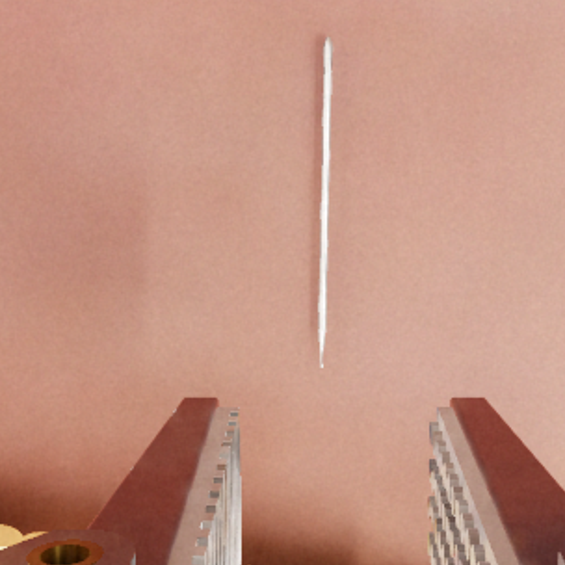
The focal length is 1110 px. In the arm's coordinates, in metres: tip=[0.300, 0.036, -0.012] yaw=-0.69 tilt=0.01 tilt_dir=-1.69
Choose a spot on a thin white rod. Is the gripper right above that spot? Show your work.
Thin white rod: pixel (328, 140)
Spot straight below the gripper: (328, 376)
Offset right in the image ~ 0.000 m
Offset up in the image ~ 0.044 m
Image right, in the arm's axes = (cos(yaw), sin(yaw)) = (cos(-0.69), sin(-0.69)) = (0.771, -0.637)
Image up, in the arm's axes = (-sin(yaw), cos(yaw)) = (0.637, 0.771)
Move = offset right * image right + offset up * image up = 0.000 * (0.771, -0.637) + 0.044 * (0.637, 0.771) = (0.028, 0.034) m
New position = tip + move = (0.300, 0.036) + (0.028, 0.034) = (0.328, 0.070) m
Distance to move = sqrt(0.028**2 + 0.034**2) = 0.044 m
Lined up (within 0.02 m)? 0.044 >= 0.02, so no
